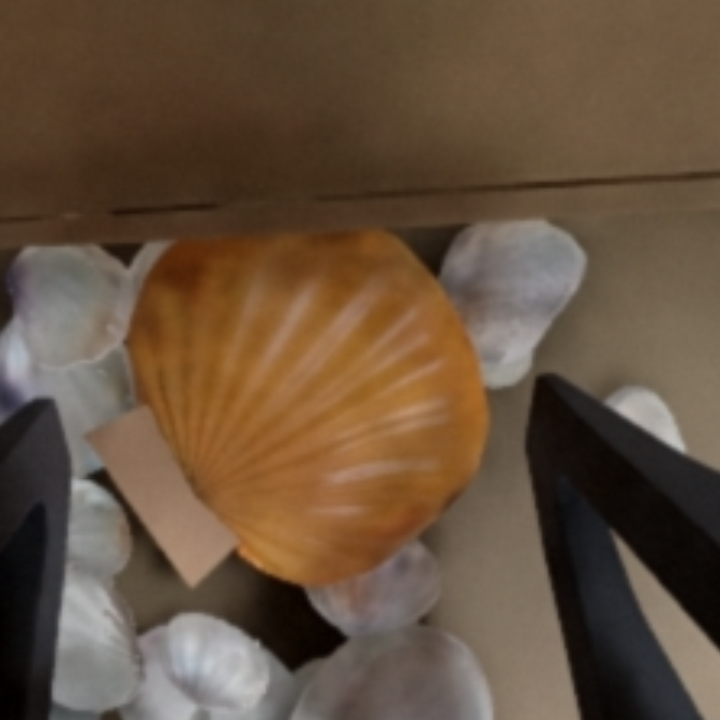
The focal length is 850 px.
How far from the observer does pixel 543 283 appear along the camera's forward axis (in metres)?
0.14

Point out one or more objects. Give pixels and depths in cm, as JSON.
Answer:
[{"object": "orange seashell", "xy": [306, 471], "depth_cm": 13.4}]

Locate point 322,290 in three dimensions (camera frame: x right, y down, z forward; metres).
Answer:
(-0.006, -0.011, 0.137)

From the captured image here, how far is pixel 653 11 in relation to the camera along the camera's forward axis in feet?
0.23

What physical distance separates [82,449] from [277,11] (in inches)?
3.93

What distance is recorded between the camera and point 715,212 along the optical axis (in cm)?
16.1

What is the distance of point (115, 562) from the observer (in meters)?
0.14

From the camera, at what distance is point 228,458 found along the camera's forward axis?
0.13 m

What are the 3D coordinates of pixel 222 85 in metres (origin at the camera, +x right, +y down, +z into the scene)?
(-0.012, -0.024, 0.071)

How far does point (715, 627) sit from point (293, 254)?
0.09 meters

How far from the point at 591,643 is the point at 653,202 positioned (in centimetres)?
5.6

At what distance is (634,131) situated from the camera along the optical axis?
0.283 ft

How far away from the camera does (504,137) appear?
0.08 m

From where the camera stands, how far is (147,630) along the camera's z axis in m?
0.15
